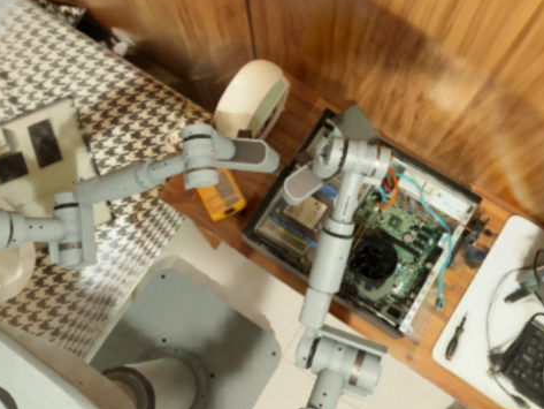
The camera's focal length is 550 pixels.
distance camera the surface at 135,399
1.18 m

From the camera, how far is the white desk mat seen at 502,322?
1.28 m

From the camera, how far is the surface at 398,277?
1.30 m

Determine whether the surface at 148,320 is positioned at a distance of less than 2.9 m from the camera. (yes/no)
yes

What depth does the camera see the surface at 146,86 at?
1.59 m

distance the surface at 146,86 and the white desk mat seen at 502,322
1.12 m

Next, the distance between the surface at 148,320 and the surface at 398,277.
0.85 m

